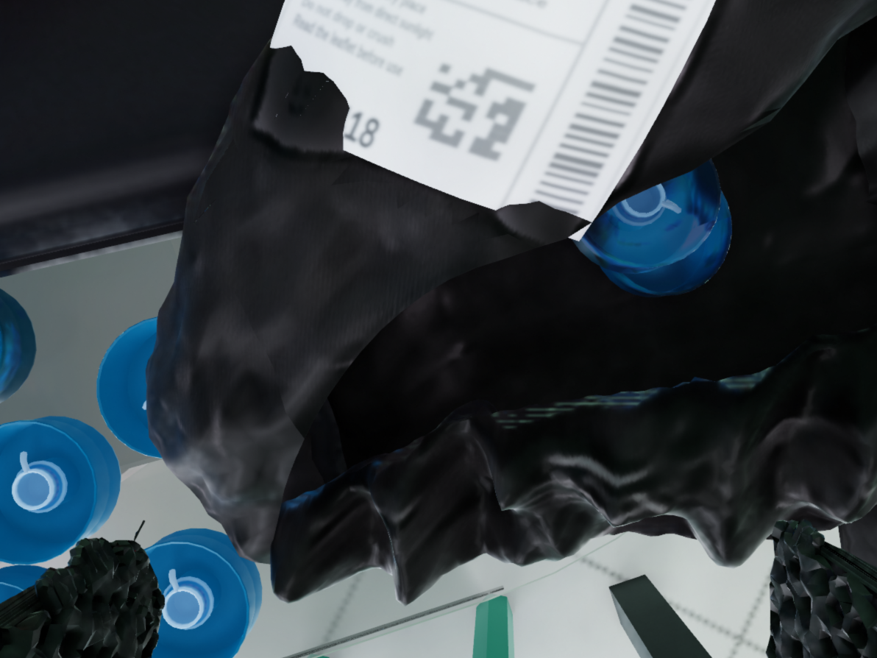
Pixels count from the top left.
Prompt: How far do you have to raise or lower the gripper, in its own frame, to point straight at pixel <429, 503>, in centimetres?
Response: down 9

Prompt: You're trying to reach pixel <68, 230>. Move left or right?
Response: left

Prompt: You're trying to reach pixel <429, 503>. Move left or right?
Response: left

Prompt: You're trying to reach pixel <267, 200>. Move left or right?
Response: left

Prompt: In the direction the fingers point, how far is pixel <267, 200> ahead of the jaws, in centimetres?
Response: 12

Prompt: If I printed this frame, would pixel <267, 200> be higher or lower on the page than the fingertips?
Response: higher

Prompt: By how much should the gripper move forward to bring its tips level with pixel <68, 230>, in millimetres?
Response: 180

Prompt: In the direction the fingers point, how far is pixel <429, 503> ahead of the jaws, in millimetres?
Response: 130

